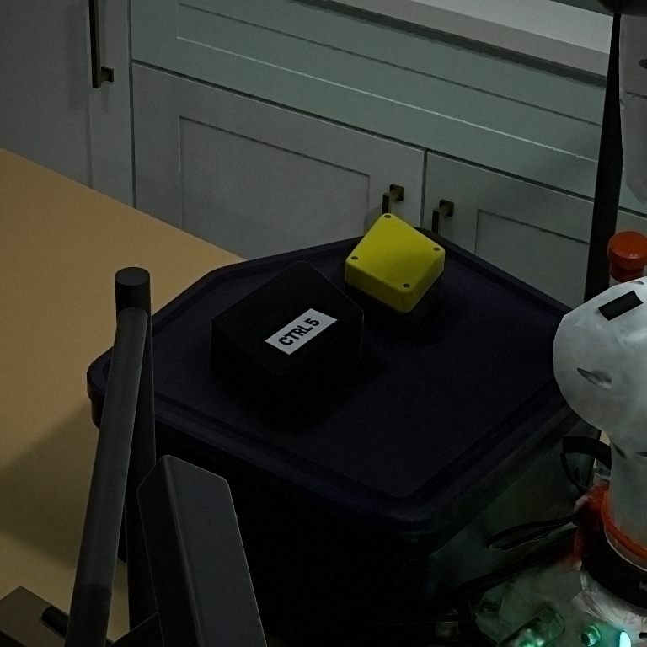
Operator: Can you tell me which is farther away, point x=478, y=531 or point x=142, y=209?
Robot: I think point x=142, y=209.
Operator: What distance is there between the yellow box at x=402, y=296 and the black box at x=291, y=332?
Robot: ~0.12 m
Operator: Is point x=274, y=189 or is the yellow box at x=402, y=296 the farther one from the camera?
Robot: It's point x=274, y=189.
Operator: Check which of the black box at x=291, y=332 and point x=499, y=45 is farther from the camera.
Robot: Looks like point x=499, y=45.
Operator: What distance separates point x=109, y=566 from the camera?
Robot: It's roughly 1.07 m from the lens.
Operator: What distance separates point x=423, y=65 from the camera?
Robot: Its depth is about 2.54 m.
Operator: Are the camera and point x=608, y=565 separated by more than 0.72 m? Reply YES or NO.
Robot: YES
